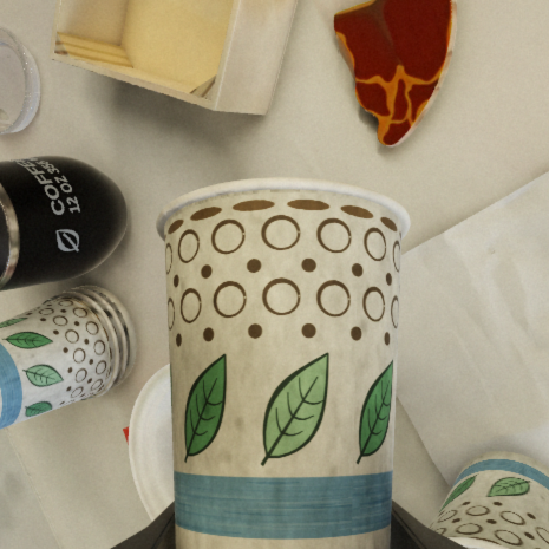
- Distance of the toy steak at (x=403, y=65) from the lens (centimeters)?
- 30.8 cm
- Which of these two is further from the camera: the clear tumbler lid at (x=4, y=74), the point at (x=425, y=21)?
- The clear tumbler lid at (x=4, y=74)
- Tell me how far into the scene the point at (x=344, y=281) sits, measured from the camera. [centimeters]
- 16.4 cm
- Estimate depth: the point at (x=286, y=313). [centimeters]
- 15.8 cm
- Determine whether the point at (x=105, y=403) is positioned farther from the camera than the point at (x=233, y=279). Yes or no?
- Yes
